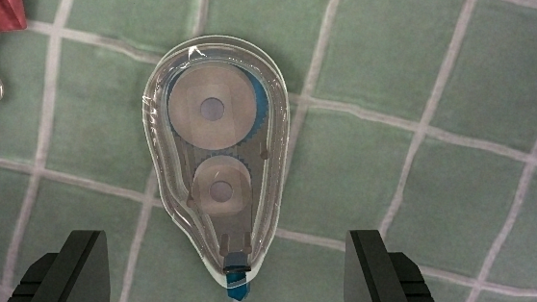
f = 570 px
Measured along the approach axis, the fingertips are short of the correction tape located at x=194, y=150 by 4.1 centimetres.
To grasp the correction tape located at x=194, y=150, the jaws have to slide left.
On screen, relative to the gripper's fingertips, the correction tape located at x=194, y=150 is higher.
